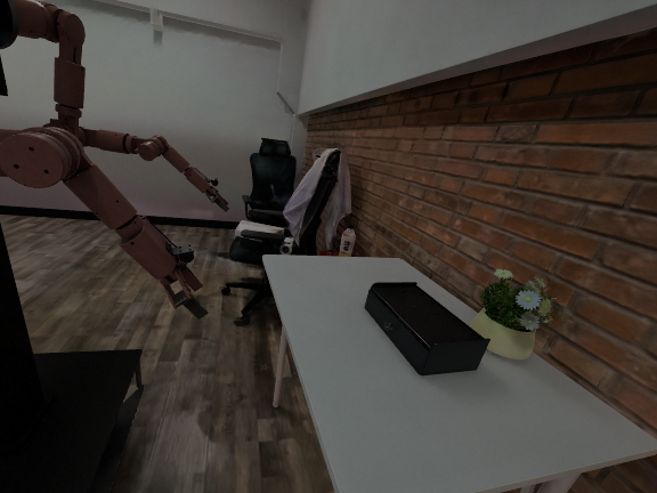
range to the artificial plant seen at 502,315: 67.8 cm.
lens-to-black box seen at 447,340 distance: 61.5 cm.
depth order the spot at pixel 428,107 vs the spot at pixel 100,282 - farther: The spot at pixel 100,282.
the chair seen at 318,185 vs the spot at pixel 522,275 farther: The chair seen at 318,185.
